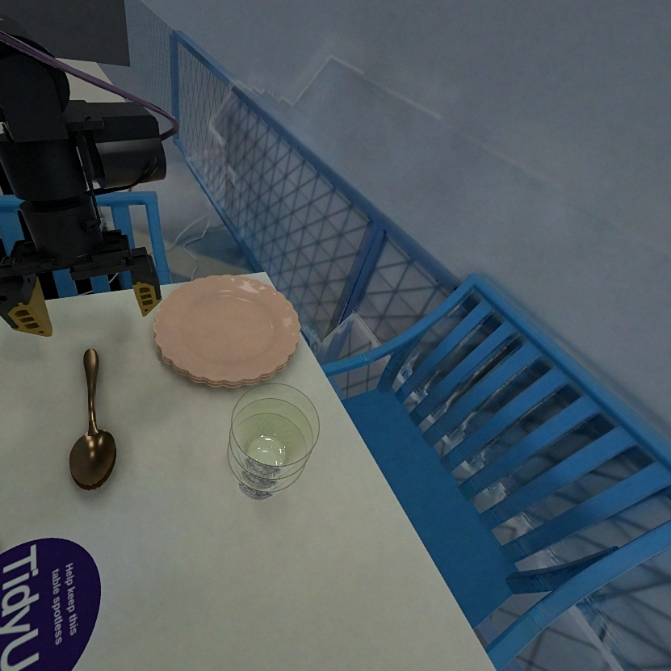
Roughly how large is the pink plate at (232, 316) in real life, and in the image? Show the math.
True size: about 22.0 cm
Edge pixels: (153, 324), (298, 331)
Apparent size = sqrt((298 - 153)^2 + (331 - 324)^2) = 145 px
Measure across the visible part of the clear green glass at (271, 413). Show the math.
True size: about 8.7 cm
Edge pixels: (261, 384), (290, 468)
Apparent size = sqrt((290 - 261)^2 + (468 - 384)^2) = 89 px
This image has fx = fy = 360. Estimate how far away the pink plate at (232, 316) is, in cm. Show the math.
Depth = focal length * true size / apparent size = 360 * 22.0 / 145 = 54.6 cm
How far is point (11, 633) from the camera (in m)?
0.30
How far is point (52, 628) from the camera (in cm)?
30.4
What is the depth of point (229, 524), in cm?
38.8
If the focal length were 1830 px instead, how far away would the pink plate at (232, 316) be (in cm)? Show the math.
Depth = focal length * true size / apparent size = 1830 * 22.0 / 145 = 277.7 cm
